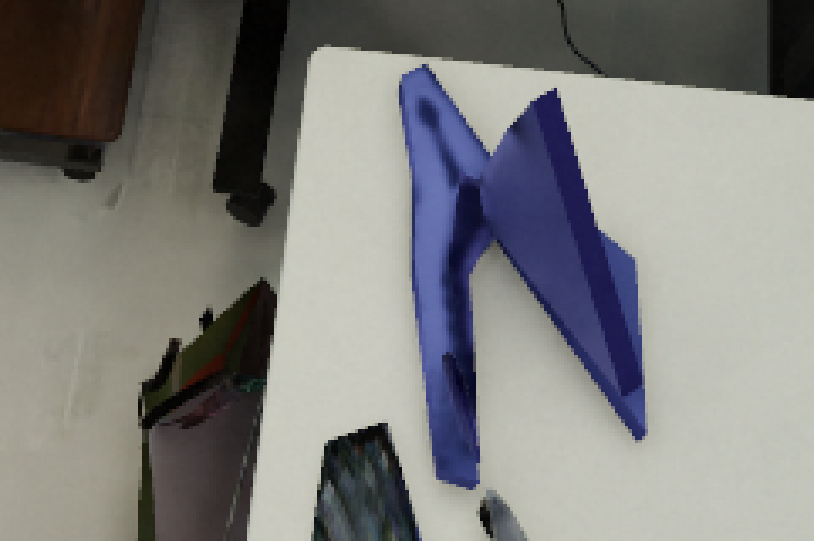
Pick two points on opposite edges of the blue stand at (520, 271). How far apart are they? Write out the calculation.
Real size: about 17.2 cm
Edge pixels: (412, 279), (638, 263)
Apparent size = sqrt((638 - 412)^2 + (279 - 263)^2) = 227 px
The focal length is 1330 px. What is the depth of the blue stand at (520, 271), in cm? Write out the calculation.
Depth = focal length * real size / apparent size = 1330 * 17.2 / 227 = 100.8 cm
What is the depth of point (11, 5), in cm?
195.8
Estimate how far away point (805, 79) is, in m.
1.90
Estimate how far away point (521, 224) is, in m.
0.95
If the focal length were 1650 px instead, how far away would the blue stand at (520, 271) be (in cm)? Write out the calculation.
Depth = focal length * real size / apparent size = 1650 * 17.2 / 227 = 125.0 cm
